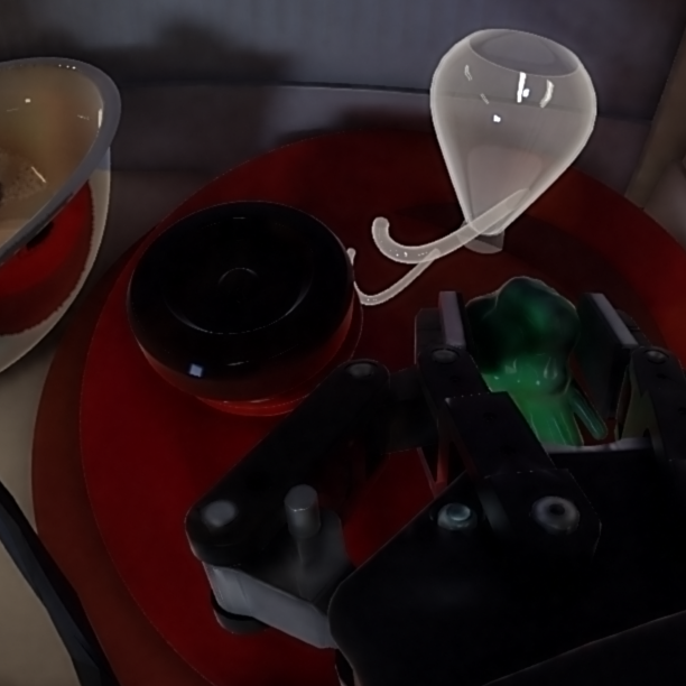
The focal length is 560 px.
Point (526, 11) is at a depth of 0.197 meters.
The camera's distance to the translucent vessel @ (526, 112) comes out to 0.159 meters.
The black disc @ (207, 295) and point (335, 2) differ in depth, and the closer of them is the black disc @ (207, 295).
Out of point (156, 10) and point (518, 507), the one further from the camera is point (156, 10).
